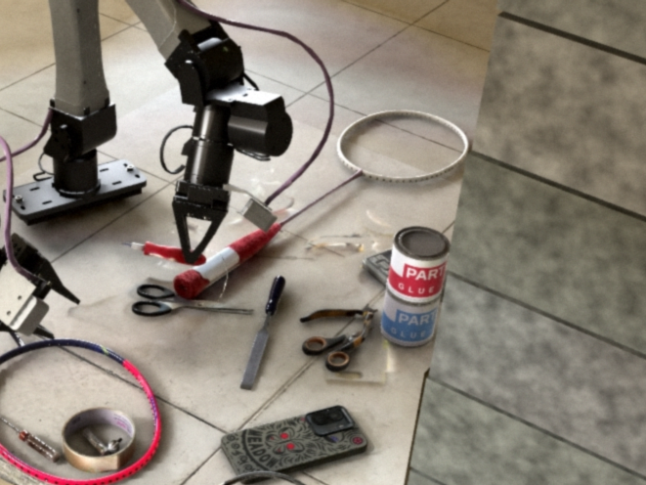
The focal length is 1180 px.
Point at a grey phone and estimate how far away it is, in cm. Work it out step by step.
Position in the image: (248, 446)
Opposite edges: (228, 461), (358, 427)
Apparent size = sqrt((358 - 228)^2 + (461 - 427)^2) = 134 px
True size: about 16.3 cm
Depth = focal length * true size / apparent size = 1180 * 16.3 / 134 = 143.5 cm
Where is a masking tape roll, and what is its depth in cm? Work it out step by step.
Position in the image: (104, 414)
Opposite edges: (61, 440), (135, 440)
Apparent size = 135 - 61 = 74 px
True size: about 8.2 cm
Depth = focal length * true size / apparent size = 1180 * 8.2 / 74 = 130.8 cm
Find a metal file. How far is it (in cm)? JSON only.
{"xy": [255, 363], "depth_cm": 149.7}
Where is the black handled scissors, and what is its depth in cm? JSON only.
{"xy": [168, 298], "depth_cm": 158.7}
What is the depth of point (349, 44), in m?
2.28
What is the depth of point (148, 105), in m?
2.00
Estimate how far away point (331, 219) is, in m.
1.78
